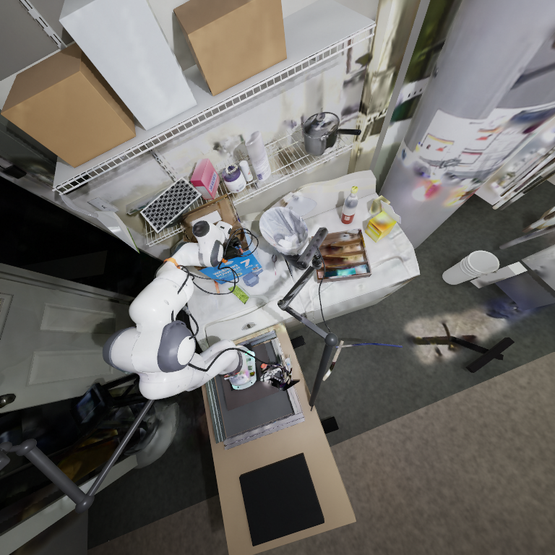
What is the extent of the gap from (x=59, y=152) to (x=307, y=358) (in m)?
1.958

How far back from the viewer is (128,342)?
0.433 meters

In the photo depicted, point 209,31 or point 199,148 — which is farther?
point 199,148

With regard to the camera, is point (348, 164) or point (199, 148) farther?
point (348, 164)

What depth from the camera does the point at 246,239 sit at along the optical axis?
37.31 inches

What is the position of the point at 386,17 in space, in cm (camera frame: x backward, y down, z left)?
(-77.9, -111.1, -46.8)

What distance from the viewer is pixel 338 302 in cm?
106.5

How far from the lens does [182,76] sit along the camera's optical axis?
0.560 m

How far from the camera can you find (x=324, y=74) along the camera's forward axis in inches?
36.40

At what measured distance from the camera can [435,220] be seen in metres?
1.423

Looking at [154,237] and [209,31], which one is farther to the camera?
[154,237]

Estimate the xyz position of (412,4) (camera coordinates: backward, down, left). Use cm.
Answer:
(-76.6, -114.7, -57.0)

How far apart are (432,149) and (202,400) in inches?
104.68

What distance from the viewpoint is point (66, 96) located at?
0.509m

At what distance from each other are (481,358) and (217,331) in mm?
1951

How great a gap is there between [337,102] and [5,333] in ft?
8.080

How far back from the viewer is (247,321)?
1.085 m

